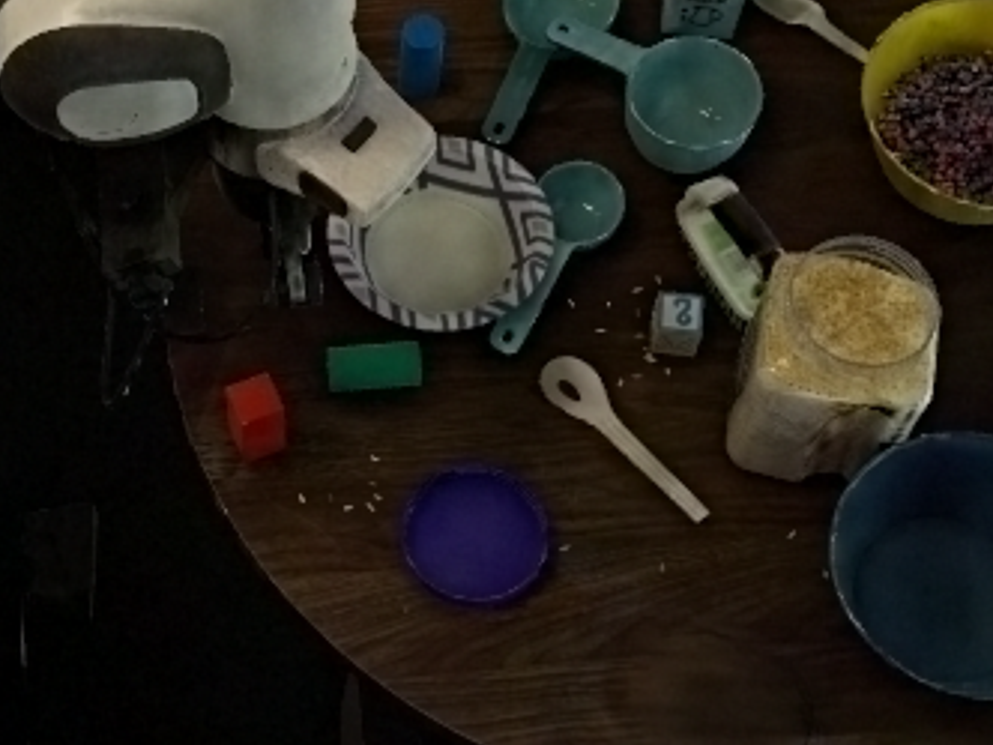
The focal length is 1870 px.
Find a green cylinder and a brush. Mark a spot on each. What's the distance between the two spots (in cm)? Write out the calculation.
Green cylinder: at (399, 372), depth ≈ 123.0 cm
Brush: at (749, 243), depth ≈ 121.6 cm
Difference across the image ≈ 24.1 cm
Depth difference = 123.0 − 121.6 = 1.4 cm
Distance = √(difference across the image² + depth difference²) = √(24.1² + 1.4²) = 24.1 cm
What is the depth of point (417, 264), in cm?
128.8
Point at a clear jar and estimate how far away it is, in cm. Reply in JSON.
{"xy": [812, 324], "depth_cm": 112.8}
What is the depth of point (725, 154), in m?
1.269
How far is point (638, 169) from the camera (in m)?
1.313
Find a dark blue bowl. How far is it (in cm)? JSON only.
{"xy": [946, 540], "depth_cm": 119.6}
